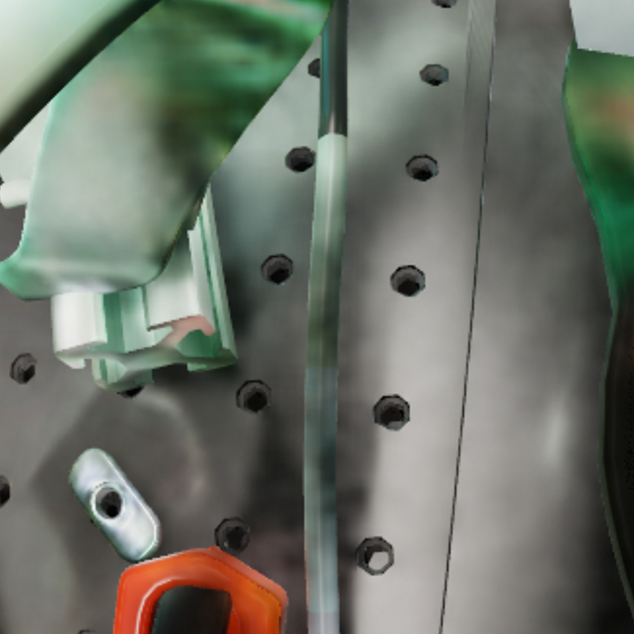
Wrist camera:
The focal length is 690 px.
### How far does the camera sit from the rail nut located at [141, 539]?
[A] 8 centimeters
[B] 25 centimeters
[C] 17 centimeters
[D] 12 centimeters
D

### need distance the surface at [461, 6] to the surface at [582, 184]
[A] 2 centimeters
[B] 8 centimeters
[C] 5 centimeters
[D] 4 centimeters
C

### Between the surface at [461, 6] and the surface at [270, 69], which is further from where the shot was taken?
[A] the surface at [270, 69]
[B] the surface at [461, 6]
B

### Need depth of the surface at [582, 184] from the camera.
[A] 38 centimeters
[B] 62 centimeters
[C] 14 centimeters
[D] 23 centimeters
C

### Looking at this photo, what's the depth of the surface at [332, 287]?
[A] 5 centimeters
[B] 10 centimeters
B

